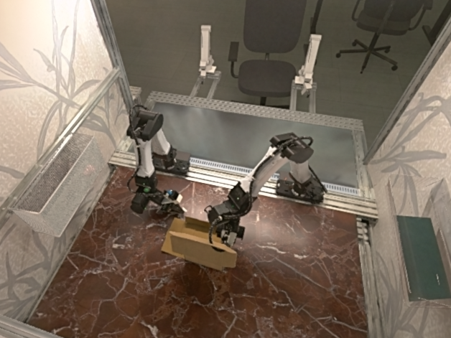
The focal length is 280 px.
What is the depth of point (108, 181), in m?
1.406
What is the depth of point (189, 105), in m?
1.699
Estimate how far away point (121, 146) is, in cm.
150.5
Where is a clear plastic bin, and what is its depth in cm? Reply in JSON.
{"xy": [415, 203], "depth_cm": 85.3}
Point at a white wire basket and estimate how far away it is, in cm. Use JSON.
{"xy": [36, 217], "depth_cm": 86.7}
